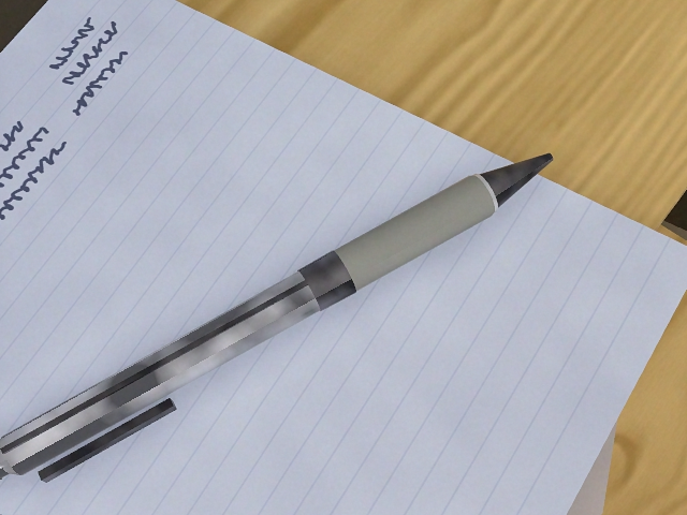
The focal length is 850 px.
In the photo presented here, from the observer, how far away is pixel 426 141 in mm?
206

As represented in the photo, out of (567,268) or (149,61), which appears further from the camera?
(149,61)

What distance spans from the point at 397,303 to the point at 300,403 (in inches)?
1.22

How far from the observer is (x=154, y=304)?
0.194m

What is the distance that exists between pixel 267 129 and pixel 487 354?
3.03 inches

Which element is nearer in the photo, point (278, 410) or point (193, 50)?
point (278, 410)

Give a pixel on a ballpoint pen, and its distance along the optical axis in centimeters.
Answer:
[104,403], 17.6 centimeters

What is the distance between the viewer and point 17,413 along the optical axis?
0.185 meters

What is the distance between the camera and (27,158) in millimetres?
211

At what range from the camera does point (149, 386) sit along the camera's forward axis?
0.582 feet

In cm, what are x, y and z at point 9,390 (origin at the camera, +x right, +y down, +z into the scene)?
(-7.4, 2.9, 18.8)

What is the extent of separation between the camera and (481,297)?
18.9 cm

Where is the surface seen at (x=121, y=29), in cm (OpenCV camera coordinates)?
(-5.9, -6.0, 22.5)

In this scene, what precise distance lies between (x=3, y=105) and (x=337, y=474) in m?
0.127

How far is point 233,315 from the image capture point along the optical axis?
18.1cm

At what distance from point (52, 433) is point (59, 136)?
0.255 ft

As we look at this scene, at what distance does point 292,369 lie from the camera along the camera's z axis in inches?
7.31
